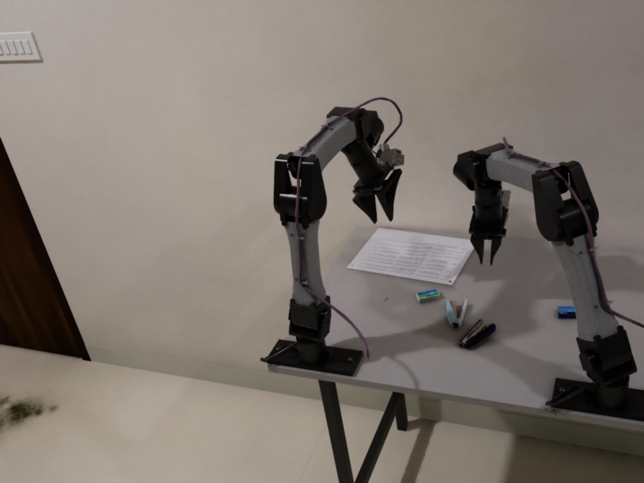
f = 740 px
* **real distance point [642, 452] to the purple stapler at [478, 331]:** 0.93 metres.
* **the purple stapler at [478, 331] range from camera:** 1.63 metres.
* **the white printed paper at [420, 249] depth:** 1.97 metres.
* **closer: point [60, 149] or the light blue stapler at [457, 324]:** The light blue stapler at [457, 324].
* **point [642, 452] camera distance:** 2.19 metres.
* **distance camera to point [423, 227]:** 2.05 metres.
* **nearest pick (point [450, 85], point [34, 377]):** Point [450, 85].
